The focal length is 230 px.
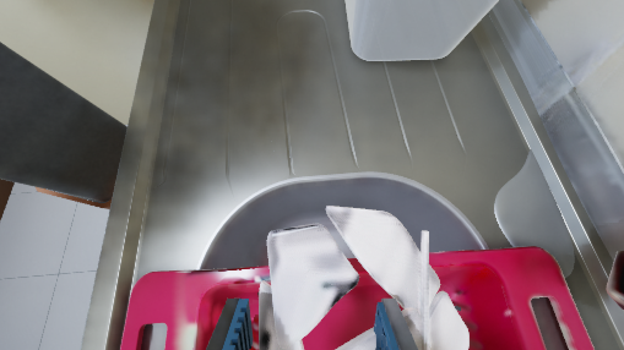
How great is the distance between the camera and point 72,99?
0.272 metres

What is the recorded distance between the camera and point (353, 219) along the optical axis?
10.5 centimetres

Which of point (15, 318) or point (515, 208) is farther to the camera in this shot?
point (15, 318)

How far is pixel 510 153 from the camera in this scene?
0.977ft

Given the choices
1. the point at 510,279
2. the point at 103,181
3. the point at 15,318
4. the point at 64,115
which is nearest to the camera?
the point at 510,279

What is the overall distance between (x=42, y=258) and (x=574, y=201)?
1.933 meters

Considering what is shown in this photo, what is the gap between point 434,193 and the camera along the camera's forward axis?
0.281 meters

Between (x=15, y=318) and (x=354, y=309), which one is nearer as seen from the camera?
(x=354, y=309)

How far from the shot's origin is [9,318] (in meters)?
1.081

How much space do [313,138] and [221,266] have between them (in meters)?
0.200

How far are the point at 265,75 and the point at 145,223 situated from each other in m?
0.249

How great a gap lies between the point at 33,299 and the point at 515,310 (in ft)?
5.992

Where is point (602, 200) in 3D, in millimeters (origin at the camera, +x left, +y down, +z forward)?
(-310, 26, 250)

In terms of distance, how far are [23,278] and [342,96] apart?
5.864ft

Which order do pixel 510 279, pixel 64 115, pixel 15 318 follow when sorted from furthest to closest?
pixel 15 318
pixel 64 115
pixel 510 279

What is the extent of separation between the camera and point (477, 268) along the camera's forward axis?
0.248 m

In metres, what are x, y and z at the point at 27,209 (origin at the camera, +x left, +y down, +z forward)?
(1.550, 0.184, 1.229)

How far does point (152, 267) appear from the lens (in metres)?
0.252

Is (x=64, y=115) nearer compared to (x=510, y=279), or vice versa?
(x=510, y=279)

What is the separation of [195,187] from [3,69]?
0.205 meters

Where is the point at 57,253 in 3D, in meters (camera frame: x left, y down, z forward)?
(1.304, 0.398, 1.166)

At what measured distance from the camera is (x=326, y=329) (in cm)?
28.5

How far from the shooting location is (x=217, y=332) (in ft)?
0.275
